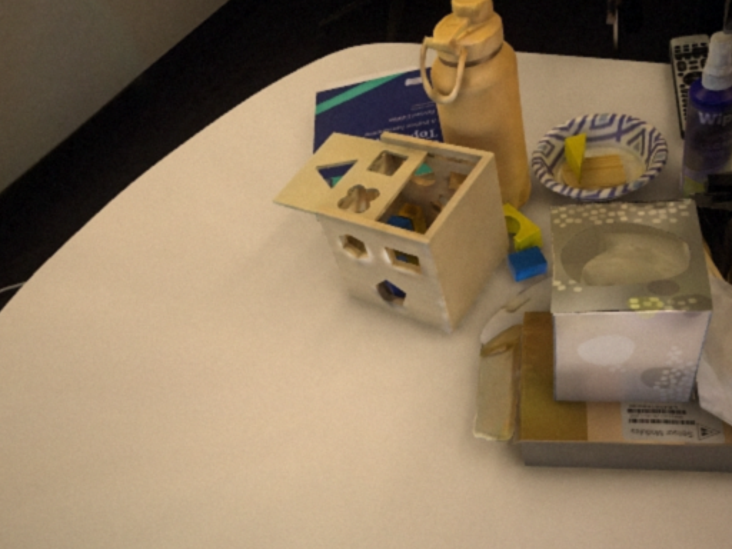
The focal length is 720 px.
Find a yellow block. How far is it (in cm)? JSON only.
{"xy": [525, 232], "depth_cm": 80.8}
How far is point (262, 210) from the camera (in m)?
1.014
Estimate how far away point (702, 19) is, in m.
1.048
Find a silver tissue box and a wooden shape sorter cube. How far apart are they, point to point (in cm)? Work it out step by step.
Silver tissue box: pixel (648, 319), depth ≈ 52.5 cm
Wooden shape sorter cube: pixel (451, 276), depth ≈ 73.8 cm
Offset in the image plane ≈ 11.6 cm
Depth offset = 73.8 - 52.5 = 21.3 cm
Total distance = sqrt(offset in the image plane^2 + depth offset^2) = sqrt(11.6^2 + 21.3^2) = 24.3 cm
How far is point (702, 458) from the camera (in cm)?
59.5
